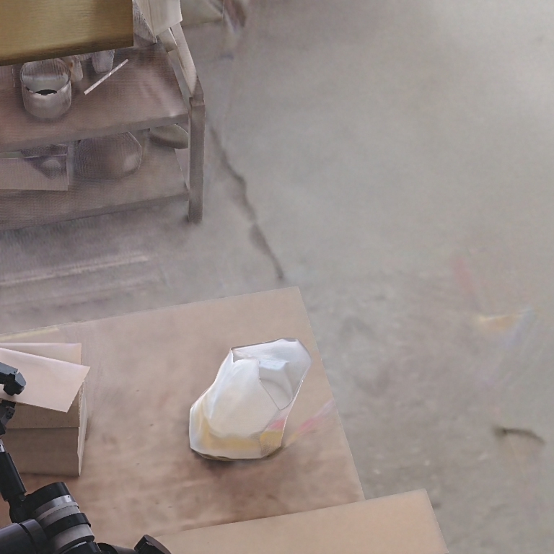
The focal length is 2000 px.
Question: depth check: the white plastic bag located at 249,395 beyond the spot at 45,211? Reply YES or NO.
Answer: NO

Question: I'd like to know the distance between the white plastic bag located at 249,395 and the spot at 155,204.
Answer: Approximately 1.69 meters

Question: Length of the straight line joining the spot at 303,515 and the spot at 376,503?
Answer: Approximately 0.17 meters

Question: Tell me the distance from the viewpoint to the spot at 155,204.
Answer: Approximately 6.01 meters

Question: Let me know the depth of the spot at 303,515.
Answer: Approximately 4.44 meters

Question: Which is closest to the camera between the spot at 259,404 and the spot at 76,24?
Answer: The spot at 259,404

